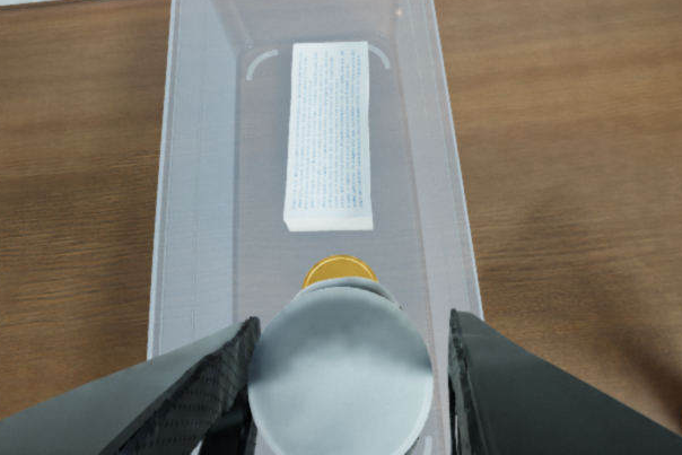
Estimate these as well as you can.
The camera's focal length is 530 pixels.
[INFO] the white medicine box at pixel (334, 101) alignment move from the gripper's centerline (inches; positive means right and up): (-0.6, +0.6)
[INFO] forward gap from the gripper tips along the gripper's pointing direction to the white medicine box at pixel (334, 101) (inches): 9.9
